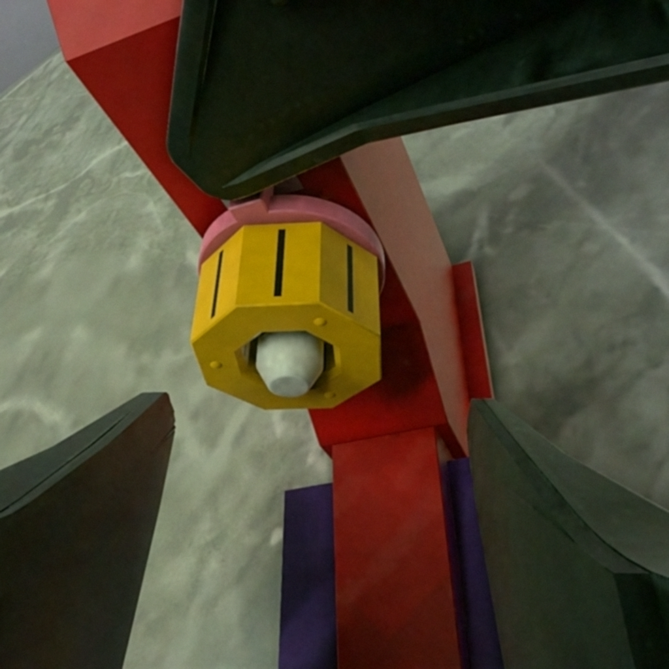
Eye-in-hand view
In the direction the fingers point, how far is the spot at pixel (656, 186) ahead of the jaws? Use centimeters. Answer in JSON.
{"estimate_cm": 9}
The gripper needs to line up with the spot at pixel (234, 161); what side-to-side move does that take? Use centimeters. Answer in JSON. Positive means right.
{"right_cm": -1}
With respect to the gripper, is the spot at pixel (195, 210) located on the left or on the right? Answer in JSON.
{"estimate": "left"}
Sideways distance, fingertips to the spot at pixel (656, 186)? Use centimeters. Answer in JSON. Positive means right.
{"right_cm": 10}
